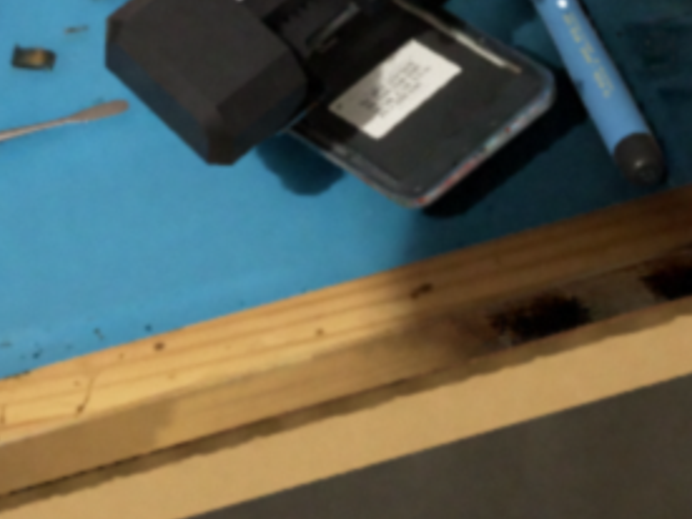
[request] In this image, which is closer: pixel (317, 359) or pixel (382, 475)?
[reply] pixel (317, 359)
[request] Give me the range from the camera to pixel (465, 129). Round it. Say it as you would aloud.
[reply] one hundred sixty-eight centimetres
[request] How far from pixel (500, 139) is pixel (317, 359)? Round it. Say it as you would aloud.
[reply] ten centimetres
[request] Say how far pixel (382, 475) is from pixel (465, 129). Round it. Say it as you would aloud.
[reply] seventy-three centimetres
